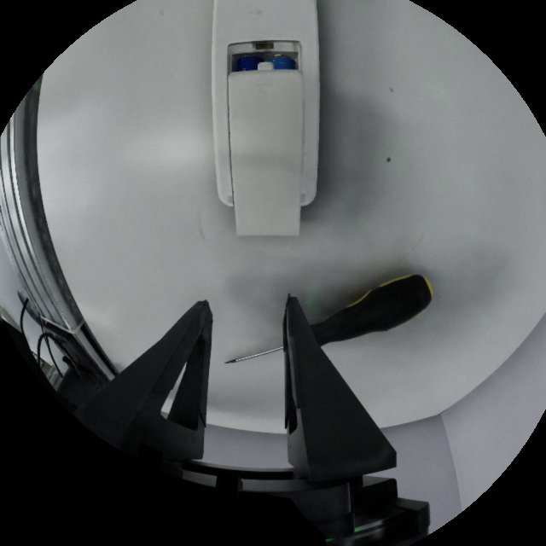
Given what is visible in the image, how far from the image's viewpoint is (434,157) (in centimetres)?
7.1

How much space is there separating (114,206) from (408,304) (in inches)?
6.66

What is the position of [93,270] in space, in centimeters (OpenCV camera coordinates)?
(-13.7, -0.2, 11.9)

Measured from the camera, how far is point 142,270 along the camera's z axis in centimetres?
11.7

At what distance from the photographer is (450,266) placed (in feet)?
0.343

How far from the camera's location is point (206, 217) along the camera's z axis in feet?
0.318

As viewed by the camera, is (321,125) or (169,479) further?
(321,125)

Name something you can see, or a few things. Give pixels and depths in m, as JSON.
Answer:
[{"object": "white remote control", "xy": [300, 42], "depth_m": 0.037}]

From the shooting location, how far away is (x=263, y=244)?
10.4 centimetres

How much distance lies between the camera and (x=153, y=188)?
3.47 inches

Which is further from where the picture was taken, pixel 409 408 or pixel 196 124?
pixel 409 408

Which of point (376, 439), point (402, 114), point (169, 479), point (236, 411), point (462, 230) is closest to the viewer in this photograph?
point (169, 479)

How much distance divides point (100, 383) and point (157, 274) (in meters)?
0.254

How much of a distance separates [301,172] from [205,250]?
6.6cm

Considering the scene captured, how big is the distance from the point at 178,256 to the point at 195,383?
2.69 inches

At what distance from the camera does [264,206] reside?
0.072 m

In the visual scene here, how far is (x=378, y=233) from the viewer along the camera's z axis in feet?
0.318

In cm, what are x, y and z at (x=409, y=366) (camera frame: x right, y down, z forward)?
(14.2, 9.7, 17.2)
